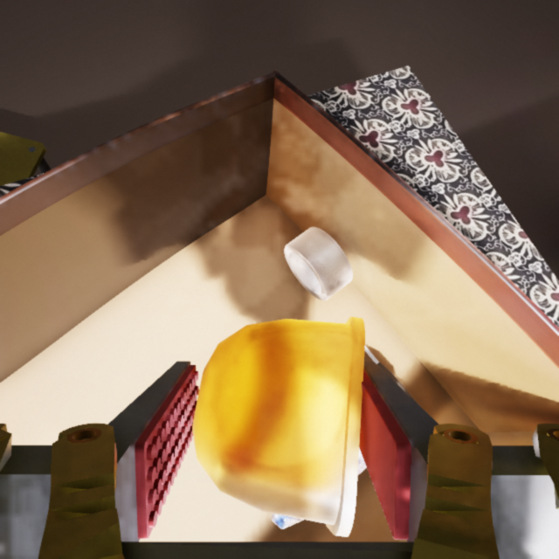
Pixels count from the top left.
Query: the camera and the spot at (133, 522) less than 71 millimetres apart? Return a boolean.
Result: False
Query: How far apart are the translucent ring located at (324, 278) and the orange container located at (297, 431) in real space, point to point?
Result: The distance of the translucent ring located at (324, 278) from the orange container located at (297, 431) is about 120 millimetres.
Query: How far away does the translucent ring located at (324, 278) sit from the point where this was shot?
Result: Looking through the camera, the translucent ring located at (324, 278) is about 233 millimetres away.
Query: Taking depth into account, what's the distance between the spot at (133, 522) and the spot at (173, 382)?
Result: The actual distance between the spot at (133, 522) and the spot at (173, 382) is close to 41 millimetres.
